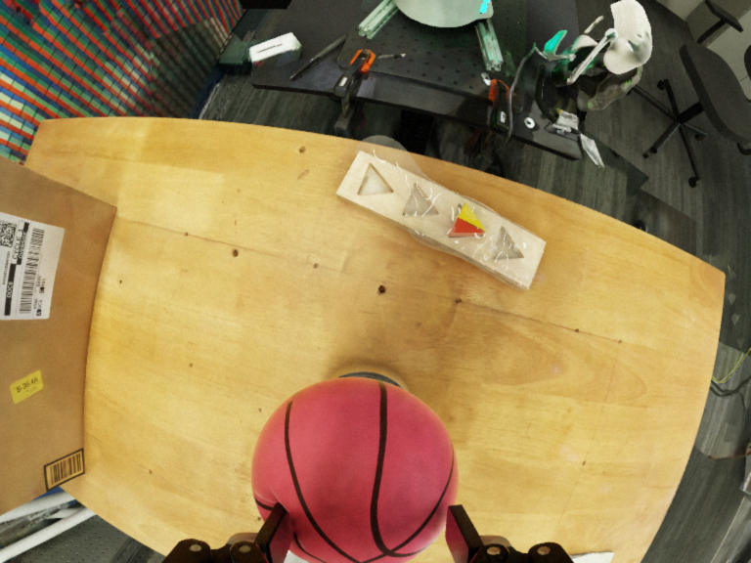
What is the distance that the fingertips are from the wooden board at 453,219? Reply in plain English.
Answer:
Right now, the wooden board at 453,219 is 252 millimeters from the gripper tips.
What is the distance that the fingertips are from the point at 364,169? Reply in plain English.
Answer:
Right now, the point at 364,169 is 291 millimeters from the gripper tips.
What is the distance that the fingertips are from the point at 613,422? Reply in plain English.
Answer:
Right now, the point at 613,422 is 345 millimeters from the gripper tips.
What is the distance that the fingertips are from the point at 665,311? Reply in plain English.
Answer:
Right now, the point at 665,311 is 427 millimeters from the gripper tips.
